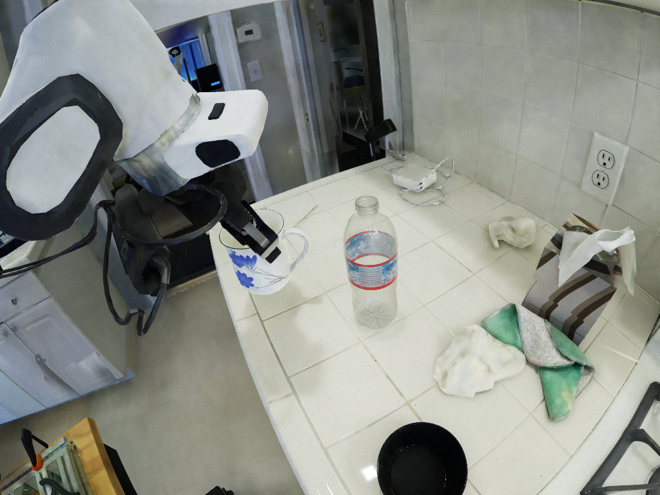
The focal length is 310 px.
required jaw opening for the clear plastic water bottle at pixel [377, 259] - 0.062 metres.
